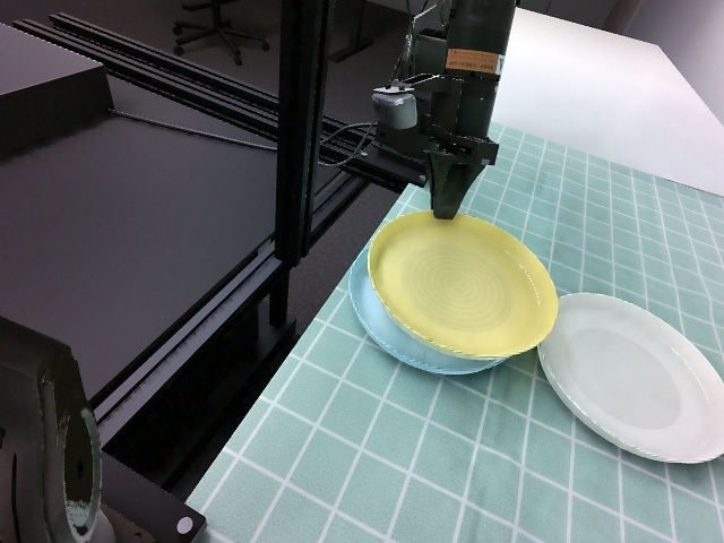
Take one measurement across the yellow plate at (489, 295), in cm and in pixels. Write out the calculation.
Real span ≈ 18.5 cm
Edge pixels: (372, 241), (551, 331)
Apparent span = √((551 − 372)² + (331 − 241)²) = 200 px
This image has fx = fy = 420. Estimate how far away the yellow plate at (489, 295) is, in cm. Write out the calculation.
Distance = focal length × real span / apparent span = 420 × 18.5 / 200 = 38.9 cm
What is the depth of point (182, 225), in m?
0.50
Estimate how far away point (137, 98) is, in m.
0.70
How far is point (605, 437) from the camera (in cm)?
35.5
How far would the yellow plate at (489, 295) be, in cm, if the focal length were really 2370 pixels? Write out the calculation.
Distance = focal length × real span / apparent span = 2370 × 18.5 / 200 = 219.2 cm
